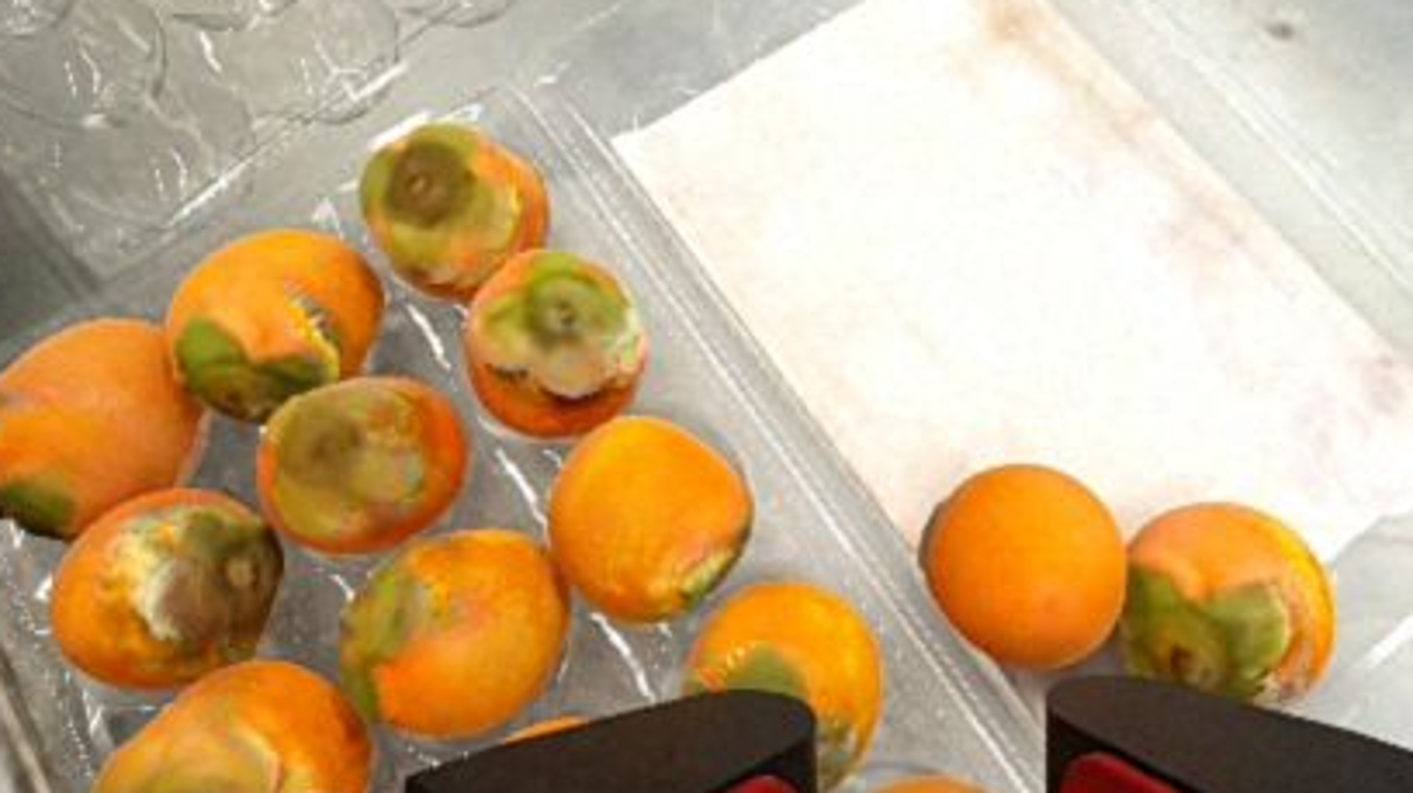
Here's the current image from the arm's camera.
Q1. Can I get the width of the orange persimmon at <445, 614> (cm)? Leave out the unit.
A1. 4.4

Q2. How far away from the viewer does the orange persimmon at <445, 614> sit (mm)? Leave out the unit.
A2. 202

